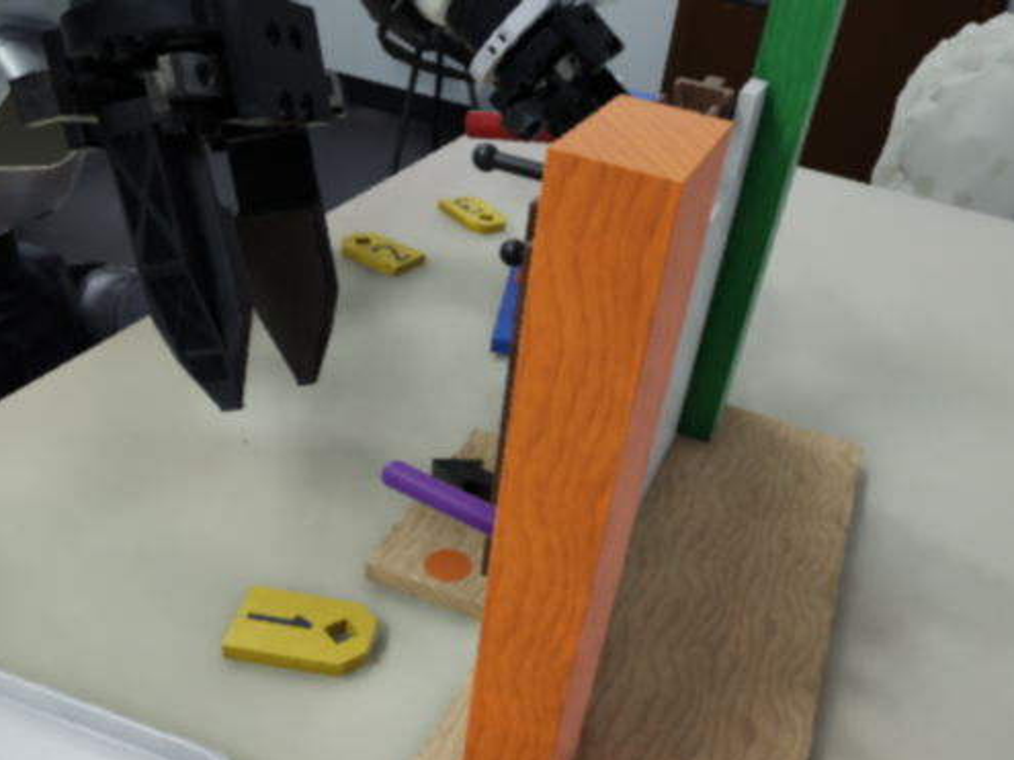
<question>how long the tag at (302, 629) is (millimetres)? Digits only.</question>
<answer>58</answer>
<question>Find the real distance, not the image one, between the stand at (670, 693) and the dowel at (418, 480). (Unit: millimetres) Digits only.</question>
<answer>166</answer>
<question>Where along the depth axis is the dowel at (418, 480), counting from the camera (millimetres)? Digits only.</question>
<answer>275</answer>
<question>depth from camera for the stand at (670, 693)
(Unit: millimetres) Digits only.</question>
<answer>388</answer>
